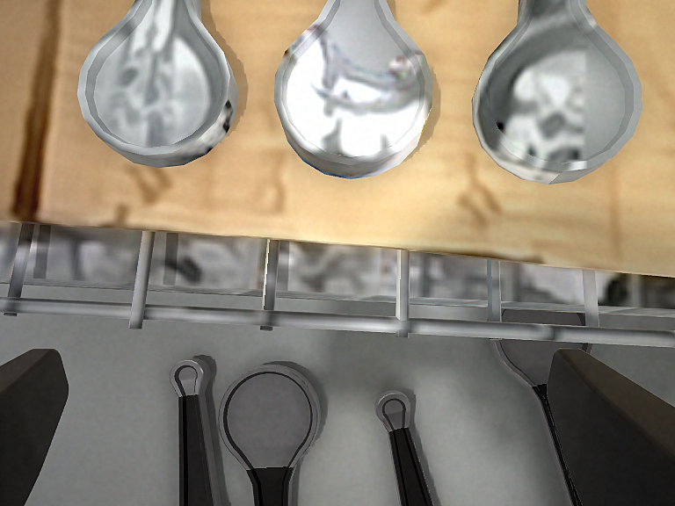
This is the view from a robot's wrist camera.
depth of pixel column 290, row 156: 20.8 centimetres
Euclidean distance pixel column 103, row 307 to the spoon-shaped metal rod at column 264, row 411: 13.0 centimetres
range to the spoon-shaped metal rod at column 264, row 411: 30.8 centimetres
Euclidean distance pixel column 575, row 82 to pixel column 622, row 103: 1.8 centimetres
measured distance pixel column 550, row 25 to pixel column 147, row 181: 15.9 centimetres
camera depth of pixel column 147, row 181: 20.8 centimetres
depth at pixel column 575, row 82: 19.8 centimetres
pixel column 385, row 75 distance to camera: 19.8 centimetres
